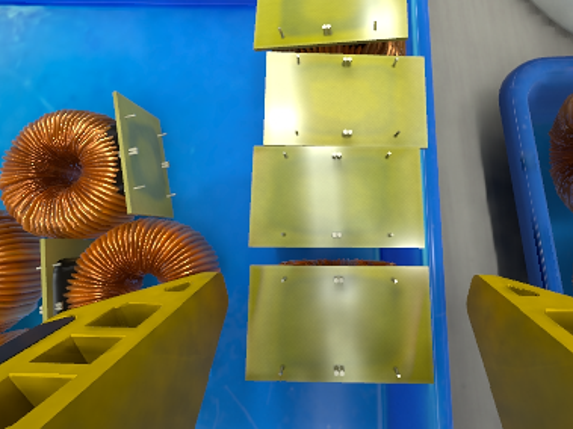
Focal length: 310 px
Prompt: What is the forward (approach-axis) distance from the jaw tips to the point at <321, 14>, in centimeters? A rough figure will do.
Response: 5

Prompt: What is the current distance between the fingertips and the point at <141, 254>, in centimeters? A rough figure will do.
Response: 8

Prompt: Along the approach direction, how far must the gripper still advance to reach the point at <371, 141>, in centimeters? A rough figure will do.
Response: 2

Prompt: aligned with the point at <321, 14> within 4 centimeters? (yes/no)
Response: no

